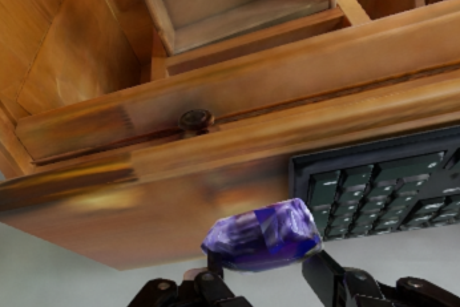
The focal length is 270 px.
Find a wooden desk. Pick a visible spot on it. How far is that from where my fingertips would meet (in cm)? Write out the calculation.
Where the fingertips would meet: pixel (260, 257), depth: about 16.4 cm
Wooden desk: pixel (254, 85), depth: about 19.4 cm
Ahead = object depth - fingertip depth = 19.4 - 16.4 = 3.0 cm
Right of the fingertips: about 0.3 cm
Down from the fingertips: about -11.3 cm
Distance = sqrt(ahead^2 + right^2 + down^2) = sqrt(3.0^2 + 0.3^2 + (-11.3)^2) = 11.7 cm
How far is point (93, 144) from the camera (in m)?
0.227
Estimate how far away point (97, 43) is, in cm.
40.2
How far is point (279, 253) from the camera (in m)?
0.133
